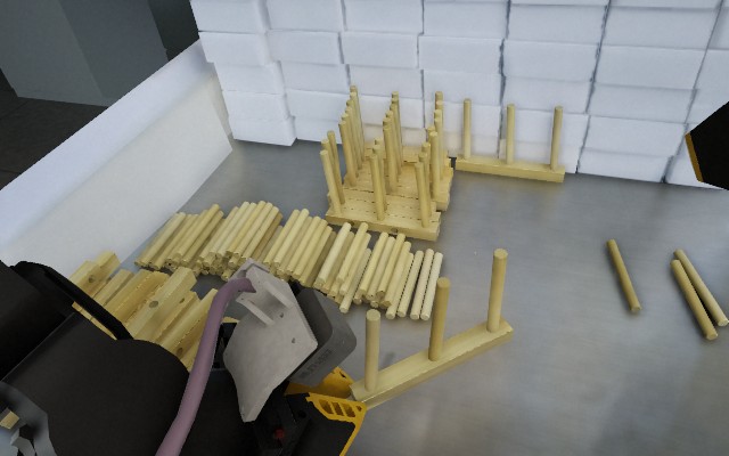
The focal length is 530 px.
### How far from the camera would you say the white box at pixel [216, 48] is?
Approx. 70.0 cm.

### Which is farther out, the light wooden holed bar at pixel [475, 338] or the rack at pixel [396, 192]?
The rack.

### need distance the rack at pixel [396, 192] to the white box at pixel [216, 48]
Approx. 30.5 cm.

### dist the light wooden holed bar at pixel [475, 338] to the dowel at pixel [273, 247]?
Approx. 24.7 cm.

